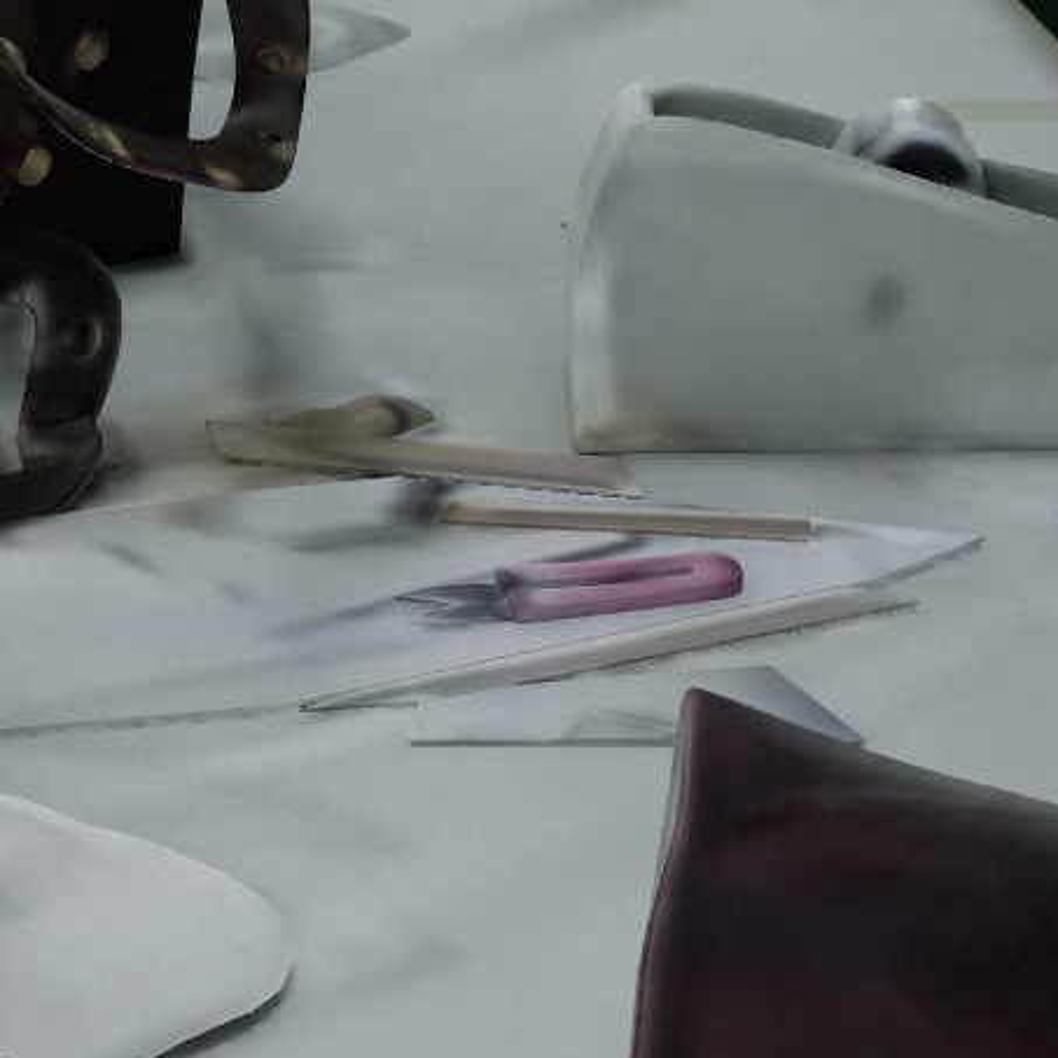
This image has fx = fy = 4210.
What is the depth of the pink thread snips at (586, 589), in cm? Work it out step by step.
Actual span ≈ 9.6 cm
Edges: (406, 601), (742, 579)
Apparent span = √((742 − 406)² + (601 − 579)²) = 337 px
Distance = focal length × actual span ÷ apparent span = 4210 × 9.6 ÷ 337 = 119.9 cm
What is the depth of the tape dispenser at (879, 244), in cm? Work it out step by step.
Actual span ≈ 10.7 cm
Edges: (879, 102), (879, 452)
Apparent span = 452 − 102 = 350 px
Distance = focal length × actual span ÷ apparent span = 4210 × 10.7 ÷ 350 = 128.7 cm
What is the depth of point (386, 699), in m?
1.142
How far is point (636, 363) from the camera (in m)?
1.283
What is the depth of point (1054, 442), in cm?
129.5
